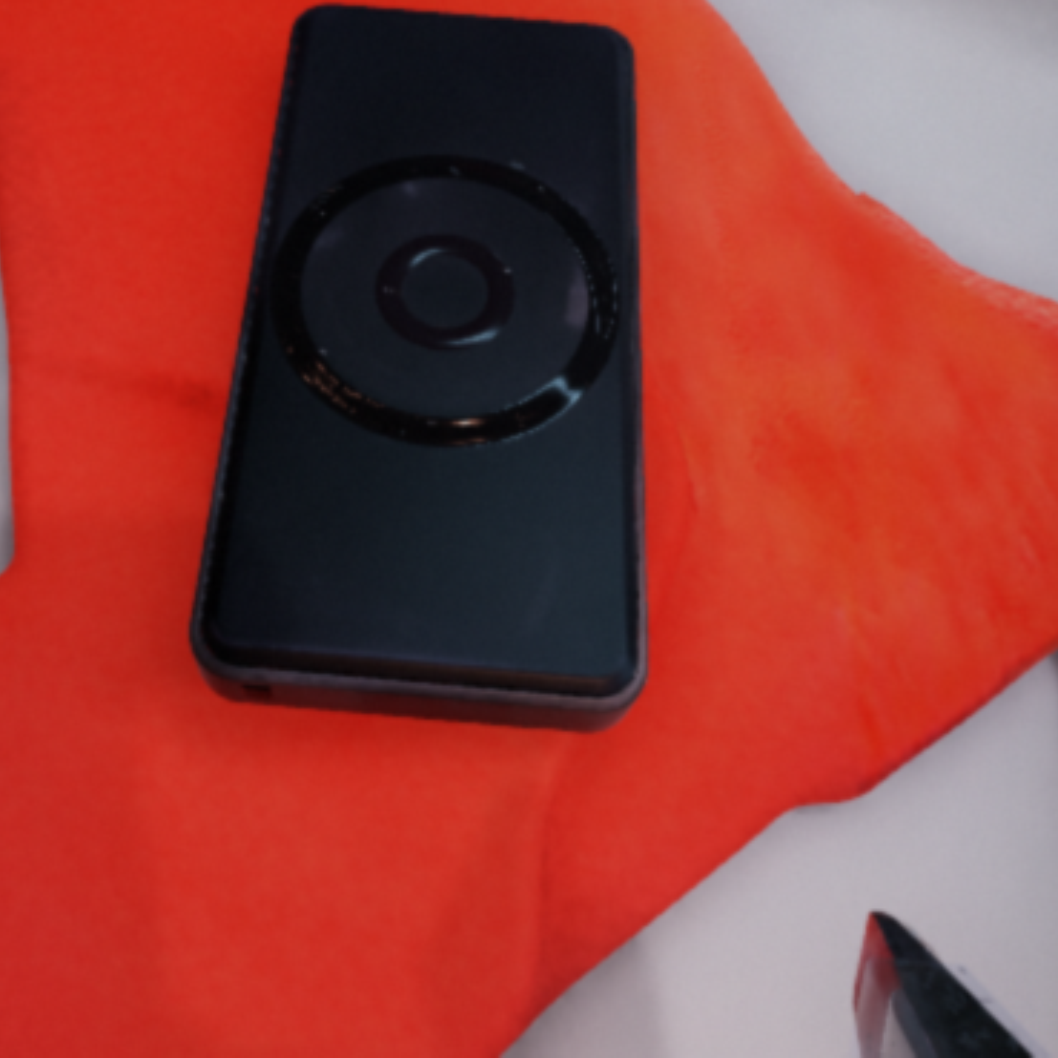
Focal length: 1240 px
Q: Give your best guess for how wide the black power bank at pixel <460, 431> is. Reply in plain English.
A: Around 0.069 metres across.
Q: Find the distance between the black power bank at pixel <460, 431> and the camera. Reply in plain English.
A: Close to 0.204 metres.
